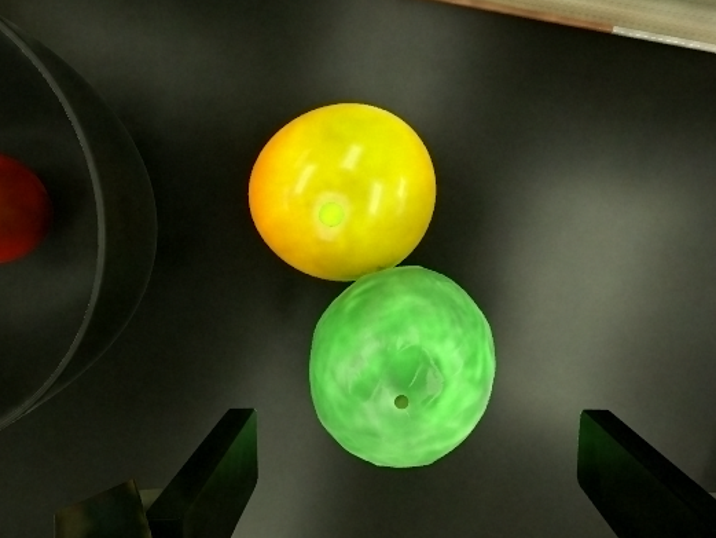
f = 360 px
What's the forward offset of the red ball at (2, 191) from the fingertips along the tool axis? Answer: about 45mm
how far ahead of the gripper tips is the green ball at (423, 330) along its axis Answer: about 11mm
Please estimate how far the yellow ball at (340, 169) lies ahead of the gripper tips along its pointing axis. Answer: about 19mm
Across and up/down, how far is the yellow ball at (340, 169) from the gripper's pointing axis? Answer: left 23mm, then up 77mm
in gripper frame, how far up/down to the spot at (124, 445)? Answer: down 62mm
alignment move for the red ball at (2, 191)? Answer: left 165mm, then up 72mm
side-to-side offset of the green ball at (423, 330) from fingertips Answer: right 5mm
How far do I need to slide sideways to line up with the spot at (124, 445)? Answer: left 149mm
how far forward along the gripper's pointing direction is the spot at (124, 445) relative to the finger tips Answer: about 81mm
